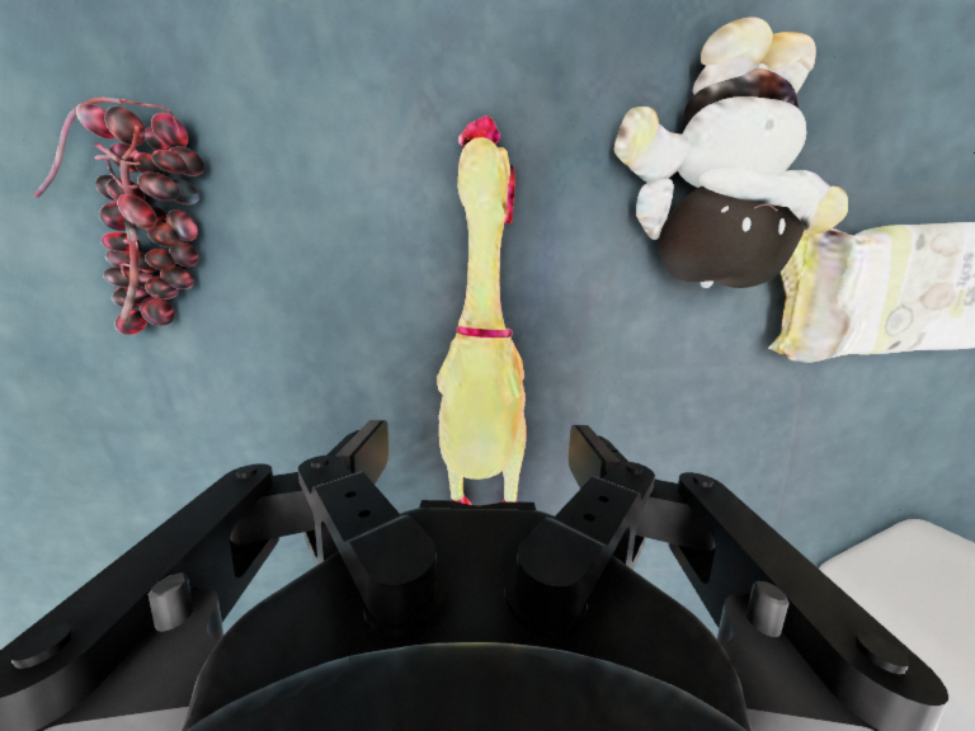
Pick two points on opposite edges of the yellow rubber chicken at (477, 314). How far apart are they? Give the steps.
Physical size ≈ 25.1 cm
Edges: (470, 123), (484, 478)
Size in the image = sqrt((484 - 470)^2 + (478 - 123)^2) = 355 px
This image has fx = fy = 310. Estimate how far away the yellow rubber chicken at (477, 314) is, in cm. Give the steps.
Distance = focal length * physical size / size in the image = 310 * 25.1 / 355 = 21.9 cm
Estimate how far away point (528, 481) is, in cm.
29.5
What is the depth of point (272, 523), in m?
0.090
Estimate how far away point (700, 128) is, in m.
0.207
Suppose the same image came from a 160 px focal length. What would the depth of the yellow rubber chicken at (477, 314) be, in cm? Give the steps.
Distance = focal length * physical size / size in the image = 160 * 25.1 / 355 = 11.3 cm
